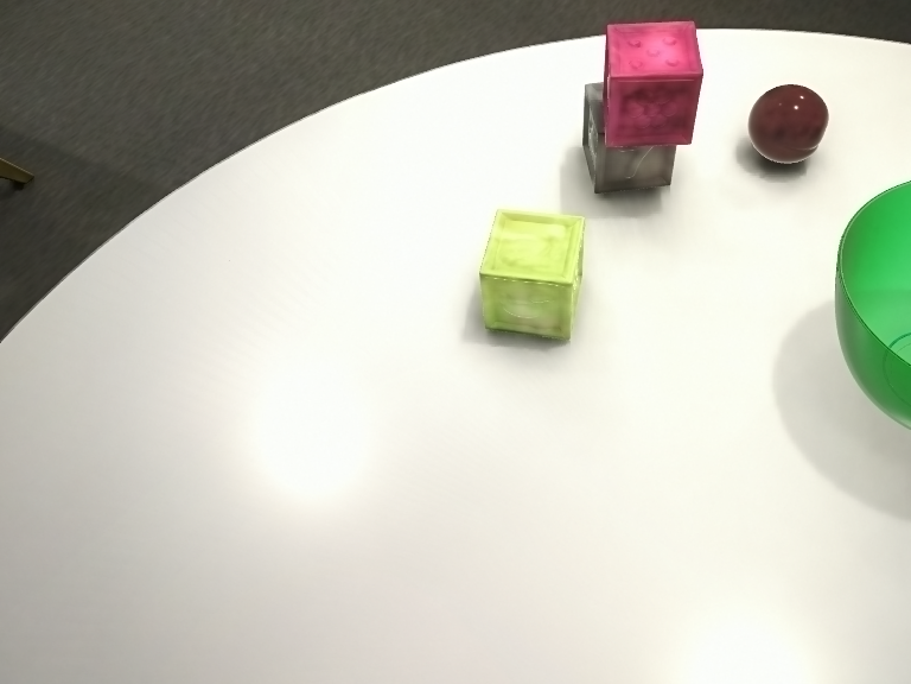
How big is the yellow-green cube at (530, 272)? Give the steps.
Real size ≈ 7.4 cm
Opposite edges: (523, 333), (538, 212)
Apparent size = √((538 - 523)² + (333 - 212)²) = 122 px
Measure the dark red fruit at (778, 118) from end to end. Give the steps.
Real size ≈ 5.0 cm
Opposite edges: (753, 106), (821, 140)
Apparent size = √((821 - 753)² + (140 - 106)²) = 76 px
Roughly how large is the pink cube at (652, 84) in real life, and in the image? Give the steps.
Real size ≈ 7.5 cm
Opposite edges: (651, 22), (654, 145)
Apparent size = √((654 - 651)² + (145 - 22)²) = 123 px
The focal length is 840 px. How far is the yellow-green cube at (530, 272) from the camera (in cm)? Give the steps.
Distance = focal length · real size / apparent size = 840 · 7.4 / 122 = 51.0 cm
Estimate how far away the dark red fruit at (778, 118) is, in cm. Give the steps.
Distance = focal length · real size / apparent size = 840 · 5.0 / 76 = 55.3 cm
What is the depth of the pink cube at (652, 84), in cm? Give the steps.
Distance = focal length · real size / apparent size = 840 · 7.5 / 123 = 51.2 cm
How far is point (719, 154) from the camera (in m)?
0.599
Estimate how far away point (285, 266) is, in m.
0.572
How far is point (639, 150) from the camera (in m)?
0.558
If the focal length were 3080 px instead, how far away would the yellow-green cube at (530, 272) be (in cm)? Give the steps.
Distance = focal length · real size / apparent size = 3080 · 7.4 / 122 = 186.8 cm
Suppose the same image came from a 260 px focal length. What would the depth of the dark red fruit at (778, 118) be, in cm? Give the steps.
Distance = focal length · real size / apparent size = 260 · 5.0 / 76 = 17.1 cm
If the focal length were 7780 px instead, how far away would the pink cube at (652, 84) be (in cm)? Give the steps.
Distance = focal length · real size / apparent size = 7780 · 7.5 / 123 = 474.4 cm
